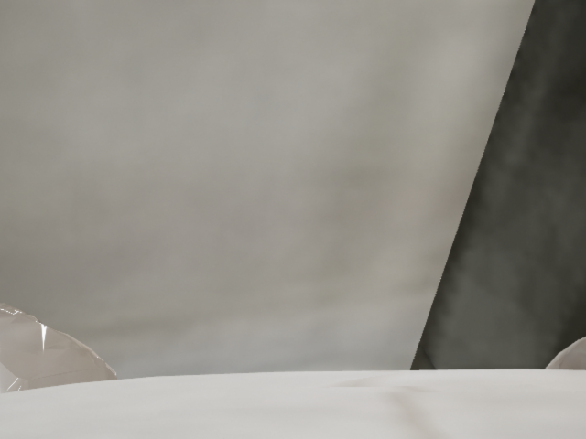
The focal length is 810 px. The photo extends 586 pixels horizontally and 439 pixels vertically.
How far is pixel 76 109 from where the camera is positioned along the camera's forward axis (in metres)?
0.128

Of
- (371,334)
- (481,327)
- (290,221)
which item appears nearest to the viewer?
(290,221)

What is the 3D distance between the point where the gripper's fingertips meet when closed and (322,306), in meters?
0.027

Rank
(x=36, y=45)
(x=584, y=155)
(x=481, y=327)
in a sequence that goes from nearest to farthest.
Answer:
1. (x=36, y=45)
2. (x=584, y=155)
3. (x=481, y=327)

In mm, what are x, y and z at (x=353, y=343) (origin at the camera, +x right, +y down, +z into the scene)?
(14, 29, 189)

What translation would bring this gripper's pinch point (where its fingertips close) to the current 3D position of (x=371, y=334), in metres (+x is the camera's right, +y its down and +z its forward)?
(0.014, 0.010, 0.039)

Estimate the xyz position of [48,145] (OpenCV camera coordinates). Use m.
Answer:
(-0.039, -0.012, 0.131)

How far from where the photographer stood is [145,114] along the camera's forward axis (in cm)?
13.3

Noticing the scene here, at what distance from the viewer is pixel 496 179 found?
0.539 m

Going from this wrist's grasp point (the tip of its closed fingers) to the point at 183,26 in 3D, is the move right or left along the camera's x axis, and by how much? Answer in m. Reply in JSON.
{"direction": "left", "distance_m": 0.022}

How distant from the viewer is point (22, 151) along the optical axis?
13.0 cm

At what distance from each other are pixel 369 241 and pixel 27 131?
0.074m

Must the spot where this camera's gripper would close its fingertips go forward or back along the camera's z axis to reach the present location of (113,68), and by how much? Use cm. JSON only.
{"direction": "back", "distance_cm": 2.4}

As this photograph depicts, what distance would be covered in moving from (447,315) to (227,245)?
1.566 feet

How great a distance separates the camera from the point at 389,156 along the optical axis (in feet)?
0.517

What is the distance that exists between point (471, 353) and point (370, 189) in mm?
452

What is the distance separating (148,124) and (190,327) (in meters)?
0.050

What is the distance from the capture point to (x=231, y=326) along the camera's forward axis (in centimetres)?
17.1

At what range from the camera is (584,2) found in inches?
17.70

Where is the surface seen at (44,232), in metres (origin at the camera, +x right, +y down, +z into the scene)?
(-0.043, 0.002, 0.141)

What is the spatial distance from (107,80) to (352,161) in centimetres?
5.0

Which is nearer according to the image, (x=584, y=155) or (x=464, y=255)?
(x=584, y=155)

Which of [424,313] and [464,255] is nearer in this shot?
[424,313]

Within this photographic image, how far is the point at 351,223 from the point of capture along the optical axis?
16.5 centimetres

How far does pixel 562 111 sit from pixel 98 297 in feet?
1.255

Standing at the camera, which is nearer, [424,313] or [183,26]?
[183,26]

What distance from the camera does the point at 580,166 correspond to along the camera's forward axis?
1.521 ft
